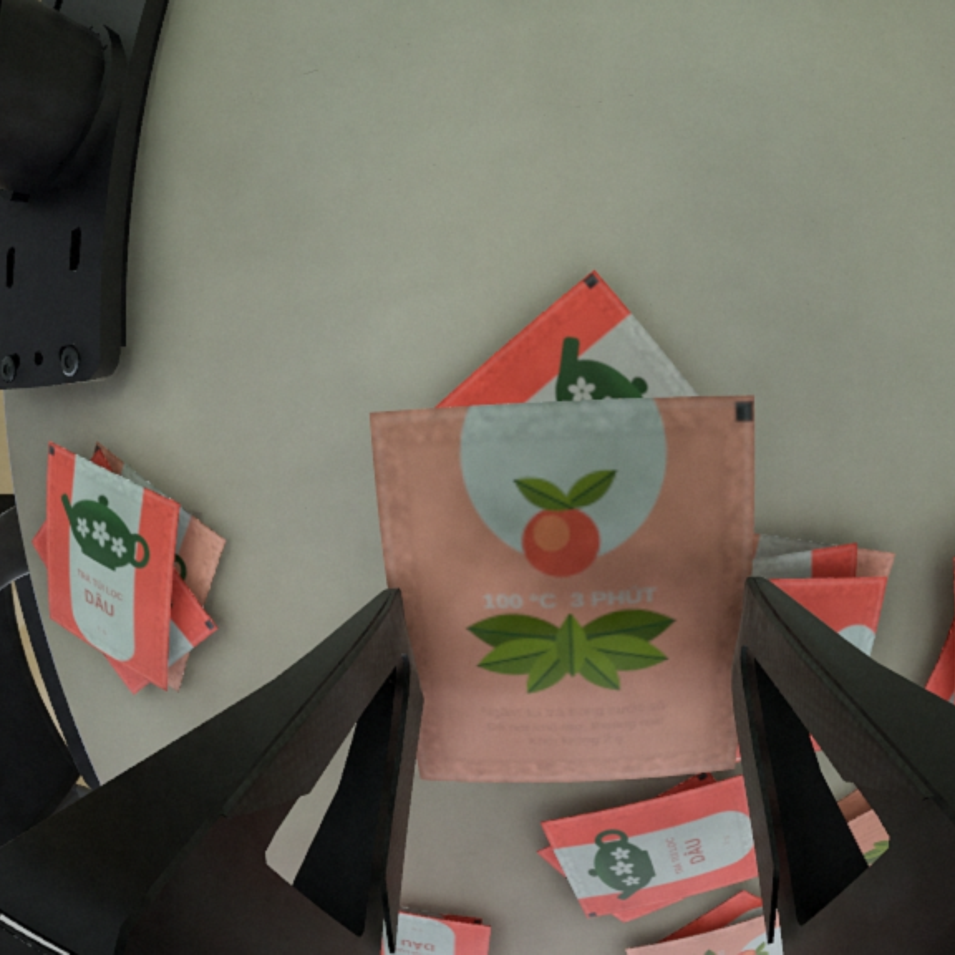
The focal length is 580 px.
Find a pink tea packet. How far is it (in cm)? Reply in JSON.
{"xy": [574, 556], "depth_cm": 9.6}
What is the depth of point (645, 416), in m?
0.09
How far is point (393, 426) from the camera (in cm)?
9.5
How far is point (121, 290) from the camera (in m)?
0.15
